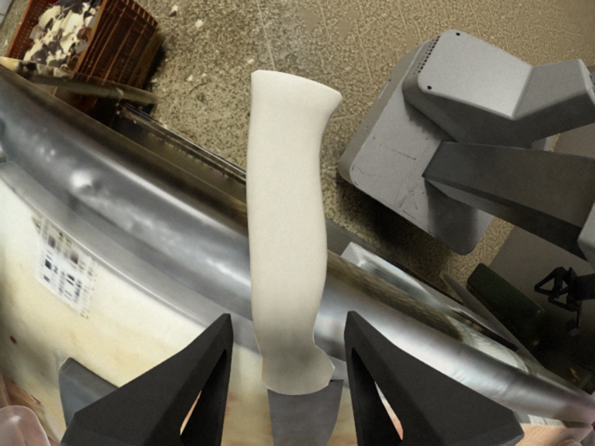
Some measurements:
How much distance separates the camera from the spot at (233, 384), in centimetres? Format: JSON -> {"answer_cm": 12.7}
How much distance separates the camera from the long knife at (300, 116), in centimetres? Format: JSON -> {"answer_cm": 7.9}
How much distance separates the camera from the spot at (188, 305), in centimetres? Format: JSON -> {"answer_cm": 11.9}
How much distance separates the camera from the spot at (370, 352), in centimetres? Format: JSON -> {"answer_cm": 7.6}
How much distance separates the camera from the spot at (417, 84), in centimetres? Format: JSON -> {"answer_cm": 57.0}
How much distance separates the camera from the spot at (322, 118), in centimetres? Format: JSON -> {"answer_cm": 8.2}
